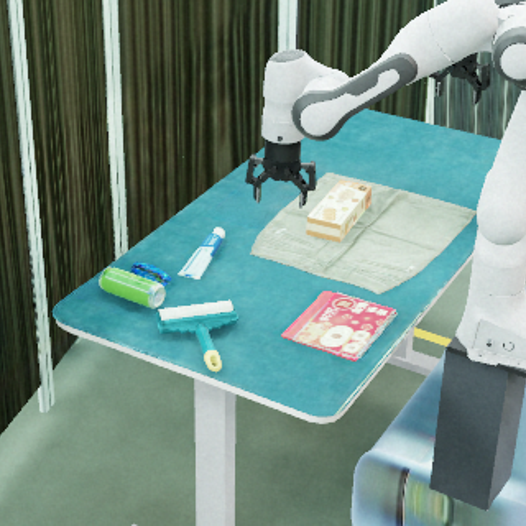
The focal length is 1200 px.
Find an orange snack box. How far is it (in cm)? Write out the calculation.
Position in the image: (329, 226)
Opposite edges: (323, 198), (354, 223)
Size in pixels = sqrt((354 - 323)**2 + (223 - 198)**2) = 40 px
Real size ~ 9.9 cm
Distance from the camera = focal length * real size / size in pixels = 1200 * 9.9 / 40 = 297.0 cm
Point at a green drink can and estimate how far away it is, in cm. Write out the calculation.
Position in the image: (109, 275)
Opposite edges: (100, 276), (164, 298)
Size in pixels = sqrt((164 - 100)**2 + (298 - 276)**2) = 68 px
Real size ~ 15.5 cm
Distance from the camera = focal length * real size / size in pixels = 1200 * 15.5 / 68 = 273.5 cm
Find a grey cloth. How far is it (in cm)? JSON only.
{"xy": [380, 262], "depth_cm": 282.9}
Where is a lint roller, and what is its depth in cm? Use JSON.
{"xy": [227, 316], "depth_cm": 258.1}
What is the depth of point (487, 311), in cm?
245.8
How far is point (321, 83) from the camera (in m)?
2.33
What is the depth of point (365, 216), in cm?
302.5
